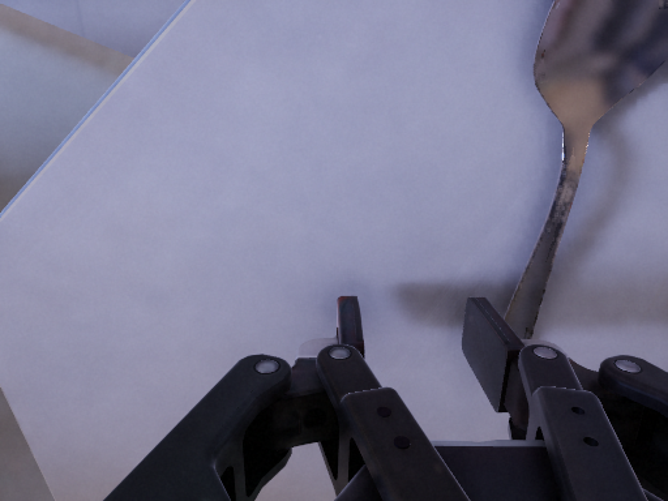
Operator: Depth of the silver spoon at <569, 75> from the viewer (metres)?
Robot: 0.131 metres
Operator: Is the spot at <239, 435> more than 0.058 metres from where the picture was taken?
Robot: yes
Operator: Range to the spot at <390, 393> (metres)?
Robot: 0.100 metres
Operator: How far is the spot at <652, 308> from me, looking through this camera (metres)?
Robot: 0.181 metres
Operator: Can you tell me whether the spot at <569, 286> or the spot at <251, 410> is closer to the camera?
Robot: the spot at <251, 410>
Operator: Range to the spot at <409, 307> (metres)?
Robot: 0.179 metres
